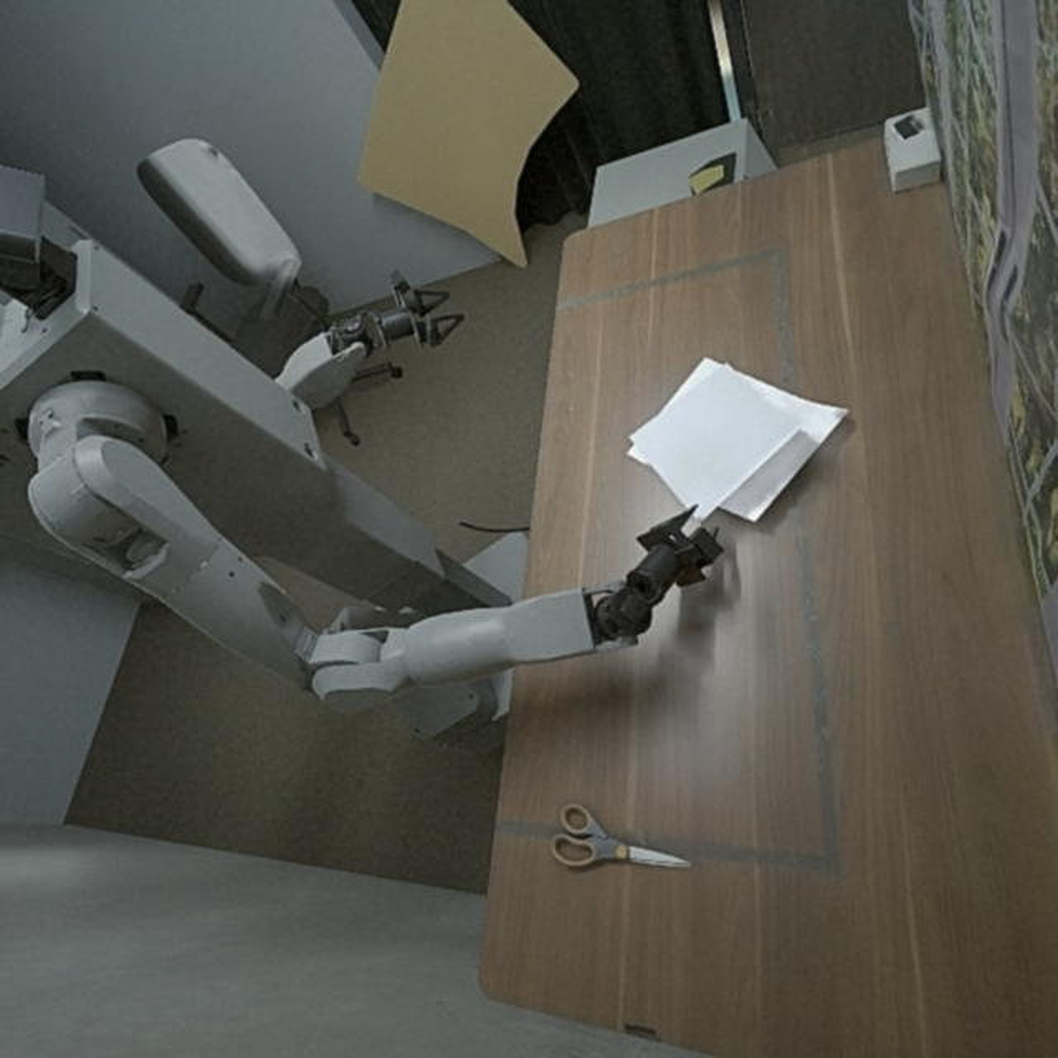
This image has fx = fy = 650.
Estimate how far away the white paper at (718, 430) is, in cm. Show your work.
Physical size ≈ 21.7 cm
Edge pixels: (662, 481), (758, 395)
Size in pixels = sqrt((758 - 662)^2 + (481 - 395)^2) = 129 px
Distance = focal length * physical size / size in pixels = 650 * 21.7 / 129 = 109.3 cm
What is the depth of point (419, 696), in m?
1.734
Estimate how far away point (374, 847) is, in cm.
207.4
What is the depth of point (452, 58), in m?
2.112
